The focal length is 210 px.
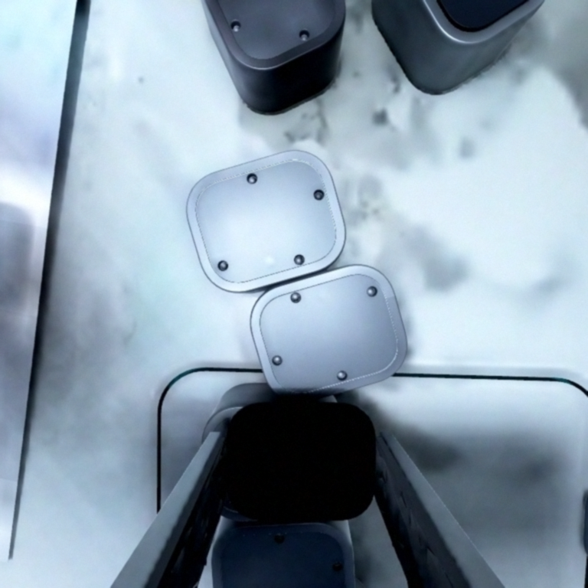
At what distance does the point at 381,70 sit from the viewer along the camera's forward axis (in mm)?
102

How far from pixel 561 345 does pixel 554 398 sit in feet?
0.09

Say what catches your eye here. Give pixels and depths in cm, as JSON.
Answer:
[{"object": "light grey block", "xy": [276, 201], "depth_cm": 8.5}]

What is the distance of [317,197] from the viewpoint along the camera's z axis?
0.09 metres

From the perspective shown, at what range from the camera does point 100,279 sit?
0.350ft

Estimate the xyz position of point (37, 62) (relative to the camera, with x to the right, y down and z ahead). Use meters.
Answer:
(-0.121, -0.109, 0.099)

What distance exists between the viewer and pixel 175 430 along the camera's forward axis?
10.9 cm

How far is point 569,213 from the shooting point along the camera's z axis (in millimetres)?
104

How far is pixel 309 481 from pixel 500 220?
14.4 cm

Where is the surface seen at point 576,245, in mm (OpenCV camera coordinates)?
(141, -24, 105)

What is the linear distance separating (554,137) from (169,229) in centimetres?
19.5

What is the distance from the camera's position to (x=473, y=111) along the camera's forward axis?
0.337 ft

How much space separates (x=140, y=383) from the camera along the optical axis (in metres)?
0.11

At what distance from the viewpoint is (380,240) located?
0.345 feet

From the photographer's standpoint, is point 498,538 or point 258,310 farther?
point 498,538

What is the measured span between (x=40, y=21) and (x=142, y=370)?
0.17 meters

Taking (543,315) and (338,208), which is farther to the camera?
(543,315)
